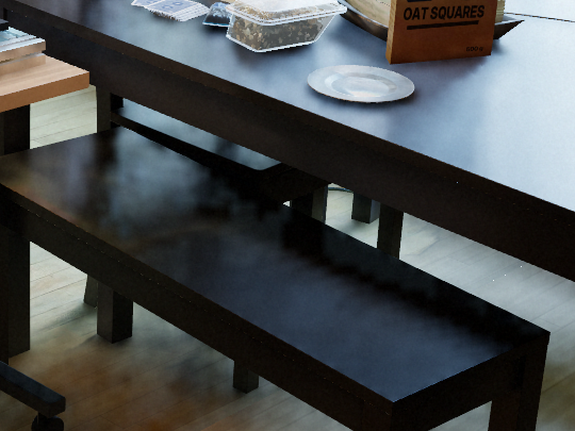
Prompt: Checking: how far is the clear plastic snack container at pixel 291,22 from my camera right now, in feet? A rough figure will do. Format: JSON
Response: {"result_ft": 9}

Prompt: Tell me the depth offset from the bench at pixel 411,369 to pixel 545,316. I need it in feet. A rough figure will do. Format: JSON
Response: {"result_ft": 4}

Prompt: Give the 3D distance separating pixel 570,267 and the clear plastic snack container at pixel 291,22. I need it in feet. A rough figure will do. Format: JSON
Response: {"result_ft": 2}

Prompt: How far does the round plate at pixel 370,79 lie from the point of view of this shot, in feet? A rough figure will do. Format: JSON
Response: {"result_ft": 9}

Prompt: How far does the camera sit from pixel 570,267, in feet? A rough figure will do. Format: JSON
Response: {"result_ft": 7}

